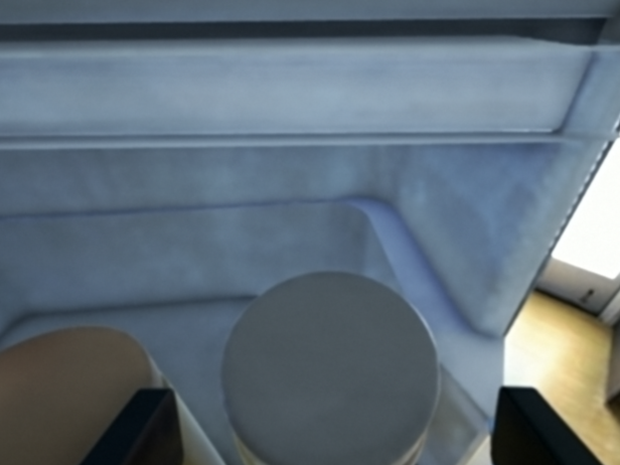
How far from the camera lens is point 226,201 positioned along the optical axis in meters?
0.222

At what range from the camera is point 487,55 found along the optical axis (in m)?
0.068

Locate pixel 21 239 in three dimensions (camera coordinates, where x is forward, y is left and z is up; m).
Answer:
(0.232, 0.201, -0.005)

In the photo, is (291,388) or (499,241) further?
(499,241)

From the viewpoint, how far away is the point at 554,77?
6.9 cm

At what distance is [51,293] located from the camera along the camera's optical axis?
0.266 metres

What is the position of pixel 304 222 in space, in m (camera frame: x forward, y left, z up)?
(0.232, 0.003, 0.008)

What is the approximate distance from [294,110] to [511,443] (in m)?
0.089

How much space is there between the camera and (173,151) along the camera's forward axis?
0.199m

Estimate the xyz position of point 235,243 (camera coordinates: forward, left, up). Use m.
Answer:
(0.242, 0.056, -0.009)

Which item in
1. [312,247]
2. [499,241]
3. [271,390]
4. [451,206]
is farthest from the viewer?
[312,247]

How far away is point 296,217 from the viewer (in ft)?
0.751

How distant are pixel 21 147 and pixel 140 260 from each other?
180 millimetres

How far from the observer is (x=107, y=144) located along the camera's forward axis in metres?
0.082

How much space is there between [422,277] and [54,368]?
0.490 ft

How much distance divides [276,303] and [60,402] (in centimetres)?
6.5

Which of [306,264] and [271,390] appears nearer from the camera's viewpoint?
[271,390]

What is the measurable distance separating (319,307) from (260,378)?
0.027 meters

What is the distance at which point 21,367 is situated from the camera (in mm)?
102

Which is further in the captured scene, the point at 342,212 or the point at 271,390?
the point at 342,212

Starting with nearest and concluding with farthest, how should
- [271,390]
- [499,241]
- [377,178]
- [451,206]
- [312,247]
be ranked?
[271,390]
[499,241]
[451,206]
[377,178]
[312,247]

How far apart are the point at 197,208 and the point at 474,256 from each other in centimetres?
18.0

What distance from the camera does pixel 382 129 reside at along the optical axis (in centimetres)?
8.0
